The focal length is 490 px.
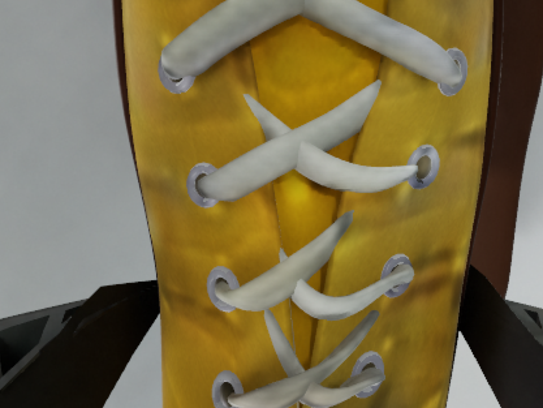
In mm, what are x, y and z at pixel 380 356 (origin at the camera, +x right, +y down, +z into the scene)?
(20, 27, 89)

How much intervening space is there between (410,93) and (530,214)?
24.9 centimetres

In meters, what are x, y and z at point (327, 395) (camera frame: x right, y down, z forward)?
(0.009, 0.029, 0.076)

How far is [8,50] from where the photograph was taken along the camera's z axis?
0.947ft

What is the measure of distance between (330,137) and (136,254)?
0.951 ft

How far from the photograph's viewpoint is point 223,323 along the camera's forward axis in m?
0.091

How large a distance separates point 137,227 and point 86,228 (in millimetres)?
35

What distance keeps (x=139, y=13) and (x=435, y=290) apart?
7.6cm

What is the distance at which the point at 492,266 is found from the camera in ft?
0.748

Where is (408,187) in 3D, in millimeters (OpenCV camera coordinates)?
(24, -3, 84)

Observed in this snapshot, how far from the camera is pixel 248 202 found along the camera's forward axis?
0.268 ft

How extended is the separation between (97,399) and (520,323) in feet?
0.266

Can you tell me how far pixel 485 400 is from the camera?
363 millimetres

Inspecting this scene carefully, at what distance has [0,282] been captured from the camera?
1.229 ft

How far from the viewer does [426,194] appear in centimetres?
8.8

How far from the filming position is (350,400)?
86 millimetres

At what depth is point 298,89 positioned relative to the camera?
0.078 meters
